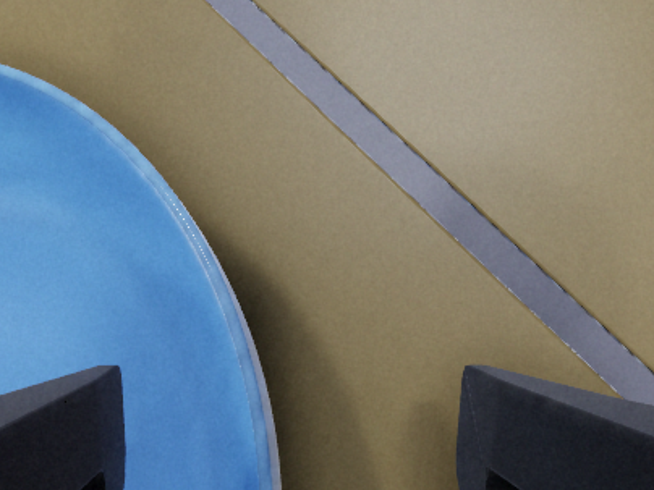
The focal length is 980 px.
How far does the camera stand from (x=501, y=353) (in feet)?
0.455

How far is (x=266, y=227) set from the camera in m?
0.153

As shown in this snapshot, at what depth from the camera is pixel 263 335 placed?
5.92 inches

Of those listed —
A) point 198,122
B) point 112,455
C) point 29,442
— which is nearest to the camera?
point 29,442

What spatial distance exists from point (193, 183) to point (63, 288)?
0.092 feet

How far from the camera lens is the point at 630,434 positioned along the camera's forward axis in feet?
0.226

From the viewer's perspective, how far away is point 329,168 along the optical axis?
0.498ft

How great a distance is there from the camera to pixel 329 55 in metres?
0.155

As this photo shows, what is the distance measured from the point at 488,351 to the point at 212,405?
0.041 m

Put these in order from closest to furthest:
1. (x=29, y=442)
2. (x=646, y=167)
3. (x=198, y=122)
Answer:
(x=29, y=442) → (x=646, y=167) → (x=198, y=122)

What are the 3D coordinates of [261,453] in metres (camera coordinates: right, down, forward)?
(-0.008, 0.024, 0.113)

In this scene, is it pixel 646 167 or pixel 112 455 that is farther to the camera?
pixel 646 167

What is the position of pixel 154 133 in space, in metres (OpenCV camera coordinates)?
(-0.029, -0.019, 0.163)

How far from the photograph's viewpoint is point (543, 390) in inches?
3.57

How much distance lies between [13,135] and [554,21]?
0.084 metres

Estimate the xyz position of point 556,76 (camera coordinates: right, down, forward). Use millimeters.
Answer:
(33, -24, 143)

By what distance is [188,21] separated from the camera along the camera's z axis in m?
0.165

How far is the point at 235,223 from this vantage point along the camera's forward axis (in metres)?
0.155

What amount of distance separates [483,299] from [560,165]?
0.072 ft

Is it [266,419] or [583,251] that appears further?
[583,251]

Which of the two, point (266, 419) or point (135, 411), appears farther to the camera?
point (135, 411)
